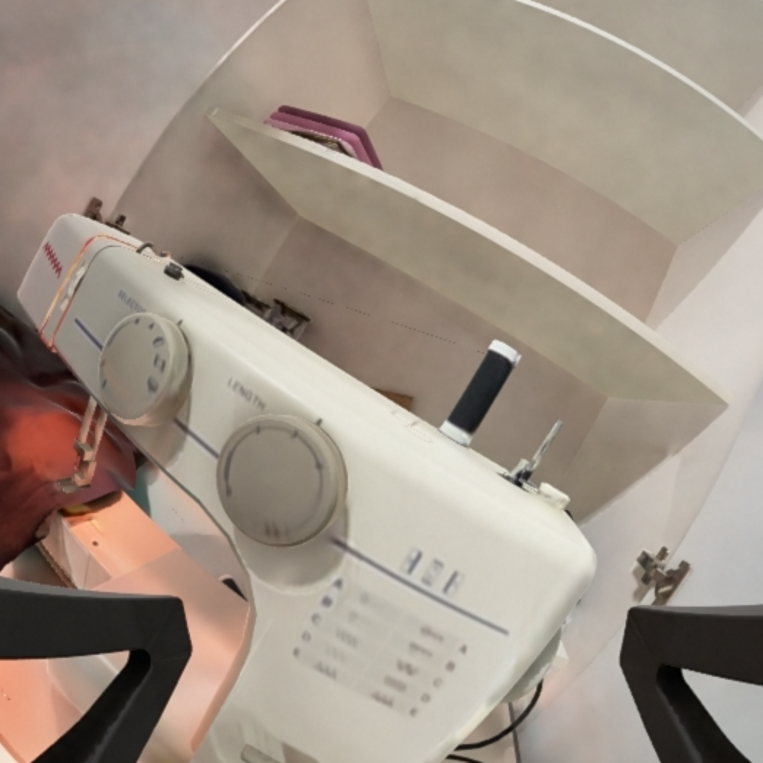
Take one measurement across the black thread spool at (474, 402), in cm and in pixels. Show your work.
Actual size ≈ 5.6 cm
Edge pixels: (453, 438), (508, 346)
Size in pixels = √((508 − 453)² + (438 − 346)²) = 107 px
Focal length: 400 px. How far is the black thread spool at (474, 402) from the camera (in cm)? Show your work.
Distance = focal length × actual size / size in pixels = 400 × 5.6 / 107 = 20.9 cm
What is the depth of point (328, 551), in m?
0.12
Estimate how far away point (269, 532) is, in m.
0.11
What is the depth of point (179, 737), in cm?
11.4
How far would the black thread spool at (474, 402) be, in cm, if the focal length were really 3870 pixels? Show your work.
Distance = focal length × actual size / size in pixels = 3870 × 5.6 / 107 = 202.5 cm
